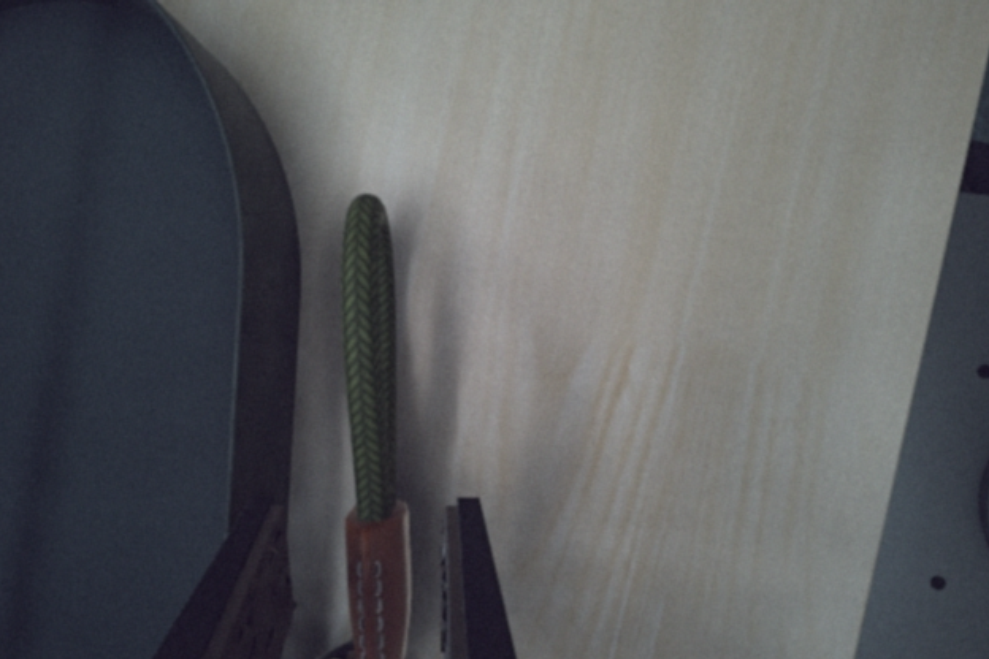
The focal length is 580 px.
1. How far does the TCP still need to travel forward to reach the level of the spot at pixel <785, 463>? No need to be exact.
Roughly 2 centimetres.
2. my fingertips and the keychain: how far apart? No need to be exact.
Roughly 4 centimetres.
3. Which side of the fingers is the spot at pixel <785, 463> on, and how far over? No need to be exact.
9 centimetres right.
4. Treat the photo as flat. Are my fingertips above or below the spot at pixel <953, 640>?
The fingertips appear above the spot at pixel <953, 640> in the photo.
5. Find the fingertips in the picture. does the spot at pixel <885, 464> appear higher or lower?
In the picture, the spot at pixel <885, 464> appears higher than the fingertips.
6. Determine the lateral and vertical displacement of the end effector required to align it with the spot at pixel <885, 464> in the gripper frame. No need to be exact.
10 centimetres right / 1 centimetre up.
